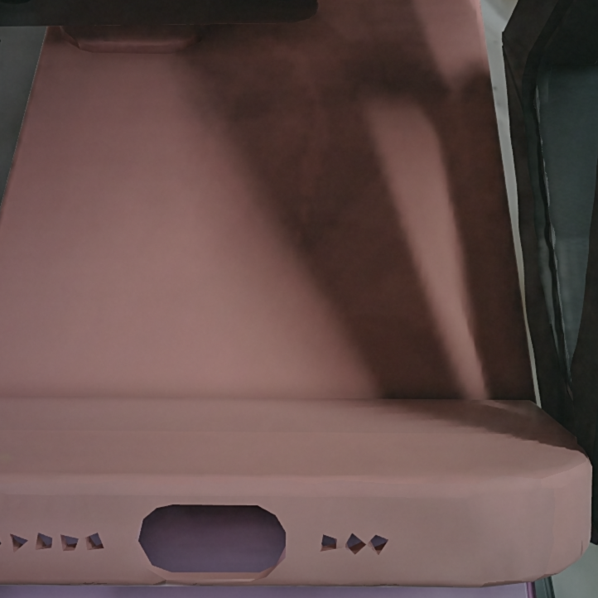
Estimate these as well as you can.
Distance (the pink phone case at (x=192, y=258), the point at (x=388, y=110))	4.1 centimeters
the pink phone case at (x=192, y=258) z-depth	12.0 centimeters
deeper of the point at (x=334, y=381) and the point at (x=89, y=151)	The point at (x=89, y=151)
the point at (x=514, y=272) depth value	11.9 centimeters
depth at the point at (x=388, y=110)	13.5 centimeters
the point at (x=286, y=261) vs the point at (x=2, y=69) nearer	The point at (x=286, y=261)
